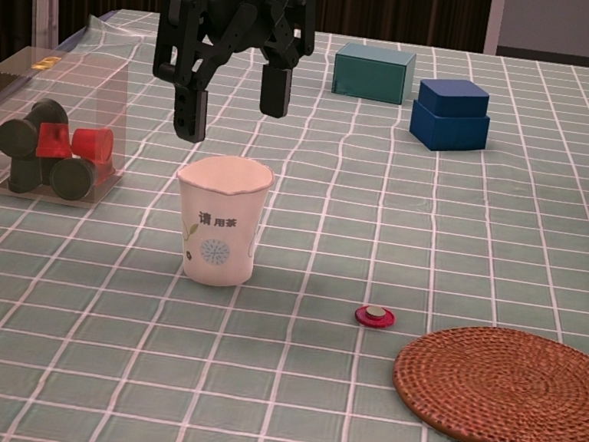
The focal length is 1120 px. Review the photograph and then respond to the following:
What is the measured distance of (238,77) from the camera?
4.418ft

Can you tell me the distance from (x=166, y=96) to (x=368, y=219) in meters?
0.37

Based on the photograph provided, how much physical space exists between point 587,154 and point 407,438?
61.8 cm

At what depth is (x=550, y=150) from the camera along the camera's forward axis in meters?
1.21

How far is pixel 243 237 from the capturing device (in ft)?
2.69

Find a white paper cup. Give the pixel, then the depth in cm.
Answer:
(238, 186), 86.6 cm

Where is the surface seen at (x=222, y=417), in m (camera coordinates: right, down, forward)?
(-0.044, 0.119, 0.676)

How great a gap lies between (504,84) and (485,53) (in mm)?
835

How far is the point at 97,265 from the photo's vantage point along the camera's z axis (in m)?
0.85

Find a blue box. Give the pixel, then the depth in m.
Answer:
(462, 124), 1.163 m

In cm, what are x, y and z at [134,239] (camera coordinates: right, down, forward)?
(-12.8, 1.4, 89.8)

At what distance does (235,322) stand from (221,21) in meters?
0.21

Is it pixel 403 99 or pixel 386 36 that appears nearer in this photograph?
pixel 403 99

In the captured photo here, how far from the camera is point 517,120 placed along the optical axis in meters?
1.29

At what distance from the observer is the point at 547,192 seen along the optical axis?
1085mm

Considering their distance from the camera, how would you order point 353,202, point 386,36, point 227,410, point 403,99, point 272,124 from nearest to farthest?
point 227,410 < point 353,202 < point 272,124 < point 403,99 < point 386,36

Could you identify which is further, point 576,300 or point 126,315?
point 576,300

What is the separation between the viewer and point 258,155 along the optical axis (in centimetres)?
110.2

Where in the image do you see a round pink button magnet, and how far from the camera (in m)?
(383, 318), 0.803 m

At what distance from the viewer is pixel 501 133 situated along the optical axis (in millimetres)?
1242
